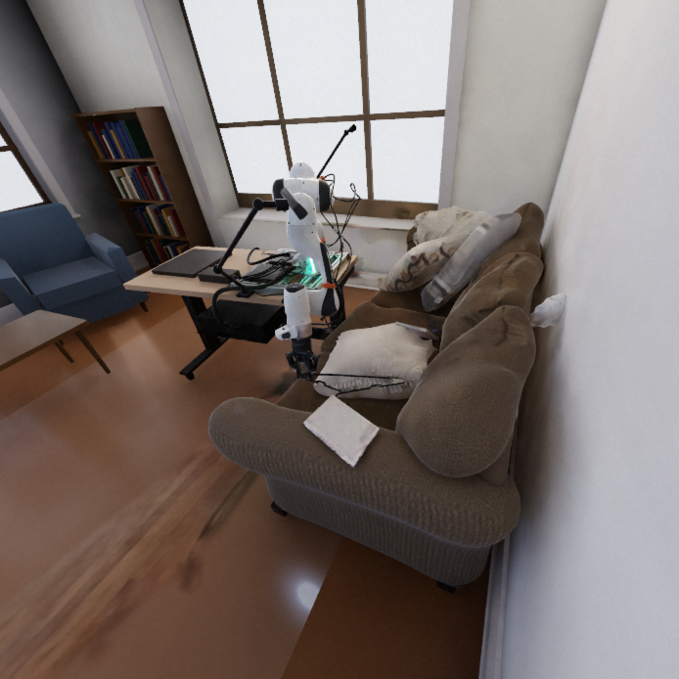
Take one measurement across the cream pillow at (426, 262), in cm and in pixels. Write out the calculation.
Real size ≈ 21.2 cm
Opposite edges: (410, 248), (437, 271)
Size in pixels = √((437 - 410)² + (271 - 248)²) = 35 px
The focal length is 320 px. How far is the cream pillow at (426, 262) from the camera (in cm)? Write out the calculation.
Distance from the camera = focal length · real size / size in pixels = 320 · 21.2 / 35 = 193.8 cm
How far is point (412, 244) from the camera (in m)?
2.424
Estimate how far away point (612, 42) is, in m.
1.227
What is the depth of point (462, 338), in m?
1.064
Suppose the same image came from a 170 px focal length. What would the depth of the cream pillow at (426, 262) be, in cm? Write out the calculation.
Distance from the camera = focal length · real size / size in pixels = 170 · 21.2 / 35 = 103.0 cm
